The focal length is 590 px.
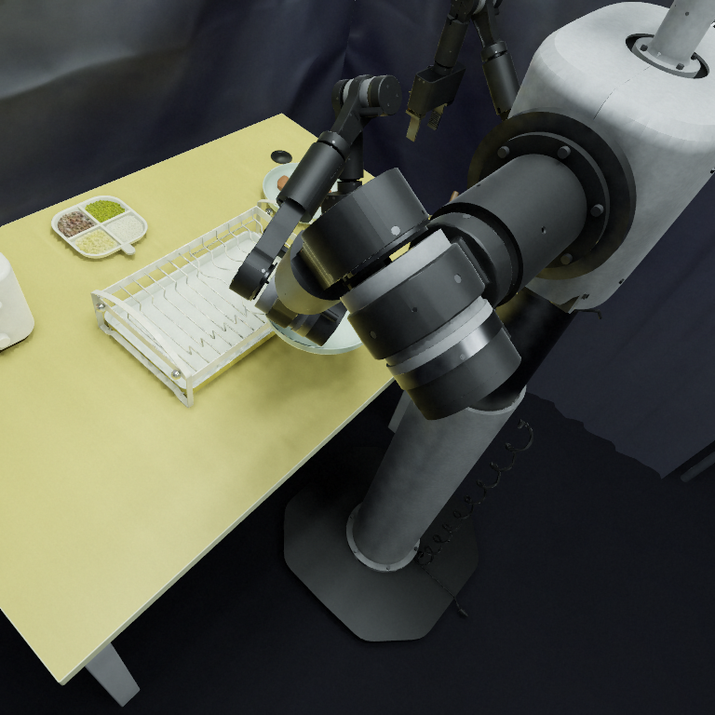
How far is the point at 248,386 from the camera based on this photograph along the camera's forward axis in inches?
42.06

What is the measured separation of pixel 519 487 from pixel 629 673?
1.887 ft

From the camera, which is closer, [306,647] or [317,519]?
[306,647]

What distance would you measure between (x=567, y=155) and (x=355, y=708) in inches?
54.84

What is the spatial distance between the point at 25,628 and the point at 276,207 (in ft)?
3.020

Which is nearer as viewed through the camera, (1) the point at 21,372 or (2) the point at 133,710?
(1) the point at 21,372

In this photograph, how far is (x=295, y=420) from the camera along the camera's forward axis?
41.13 inches

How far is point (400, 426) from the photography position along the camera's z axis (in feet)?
4.040

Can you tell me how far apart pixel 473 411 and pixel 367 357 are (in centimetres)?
24.9

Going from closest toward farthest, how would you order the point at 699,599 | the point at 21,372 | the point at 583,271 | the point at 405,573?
1. the point at 583,271
2. the point at 21,372
3. the point at 405,573
4. the point at 699,599

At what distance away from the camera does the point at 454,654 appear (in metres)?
1.565

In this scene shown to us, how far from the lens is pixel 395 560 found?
5.278 feet

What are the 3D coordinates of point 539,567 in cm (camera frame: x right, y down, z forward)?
(53.8, 62.1, 175.5)

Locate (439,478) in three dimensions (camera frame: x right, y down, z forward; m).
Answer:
(0.168, 0.247, 1.209)

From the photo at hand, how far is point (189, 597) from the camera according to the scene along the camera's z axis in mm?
1529

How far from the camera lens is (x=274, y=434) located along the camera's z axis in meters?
1.020

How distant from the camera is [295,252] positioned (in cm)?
58.9
